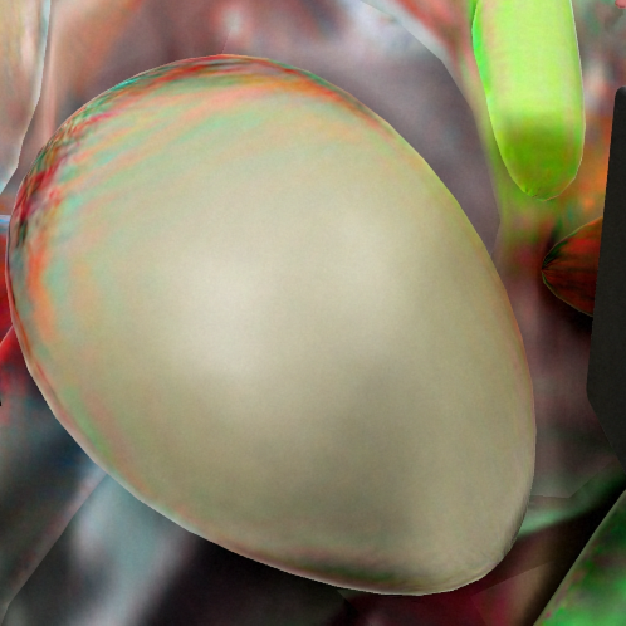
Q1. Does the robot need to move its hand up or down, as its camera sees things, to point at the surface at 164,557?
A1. Down

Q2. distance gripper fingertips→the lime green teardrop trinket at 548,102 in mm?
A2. About 35 mm

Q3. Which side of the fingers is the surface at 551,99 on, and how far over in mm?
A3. 26 mm to the right

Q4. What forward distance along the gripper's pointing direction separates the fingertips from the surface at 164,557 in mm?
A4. About 11 mm

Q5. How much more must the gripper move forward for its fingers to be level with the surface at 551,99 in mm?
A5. About 23 mm

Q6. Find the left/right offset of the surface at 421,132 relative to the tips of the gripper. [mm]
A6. 13 mm to the right

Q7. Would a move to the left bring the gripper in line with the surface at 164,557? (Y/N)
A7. Y

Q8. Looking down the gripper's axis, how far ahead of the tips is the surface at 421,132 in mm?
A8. About 21 mm

